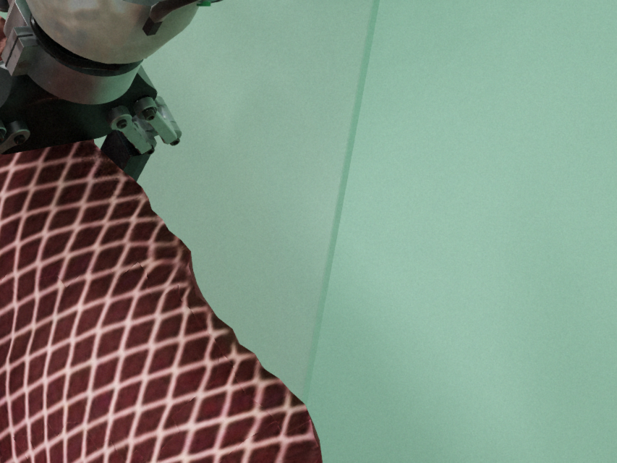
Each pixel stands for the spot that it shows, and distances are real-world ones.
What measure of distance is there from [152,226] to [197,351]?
74 mm

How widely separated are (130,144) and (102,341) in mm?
135

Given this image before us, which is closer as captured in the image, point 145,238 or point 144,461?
point 144,461

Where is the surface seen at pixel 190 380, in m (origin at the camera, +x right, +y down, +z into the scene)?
(-0.048, 0.061, 0.734)

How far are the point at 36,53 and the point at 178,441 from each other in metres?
0.175

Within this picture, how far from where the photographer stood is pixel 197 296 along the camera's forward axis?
74.8 centimetres

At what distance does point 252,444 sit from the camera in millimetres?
709

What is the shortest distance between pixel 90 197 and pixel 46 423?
0.105 metres

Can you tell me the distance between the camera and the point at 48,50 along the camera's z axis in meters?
0.747

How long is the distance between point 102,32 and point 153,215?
0.102 meters

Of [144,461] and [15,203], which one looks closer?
[144,461]

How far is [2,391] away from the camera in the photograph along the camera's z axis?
79.4 cm

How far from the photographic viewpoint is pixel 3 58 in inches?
30.04

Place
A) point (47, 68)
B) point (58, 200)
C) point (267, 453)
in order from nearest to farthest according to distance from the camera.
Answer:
point (267, 453) < point (47, 68) < point (58, 200)

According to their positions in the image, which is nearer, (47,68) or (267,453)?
(267,453)

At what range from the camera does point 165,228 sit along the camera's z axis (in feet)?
2.569

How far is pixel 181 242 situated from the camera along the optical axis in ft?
2.551

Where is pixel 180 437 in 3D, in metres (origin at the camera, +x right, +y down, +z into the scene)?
(-0.052, 0.083, 0.722)

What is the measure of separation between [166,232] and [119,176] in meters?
0.044

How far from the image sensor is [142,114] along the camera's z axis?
32.35 inches

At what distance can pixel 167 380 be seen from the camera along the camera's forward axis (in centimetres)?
73.7

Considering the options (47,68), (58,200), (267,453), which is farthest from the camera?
(58,200)

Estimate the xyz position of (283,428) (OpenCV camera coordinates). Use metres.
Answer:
(-0.010, 0.078, 0.709)
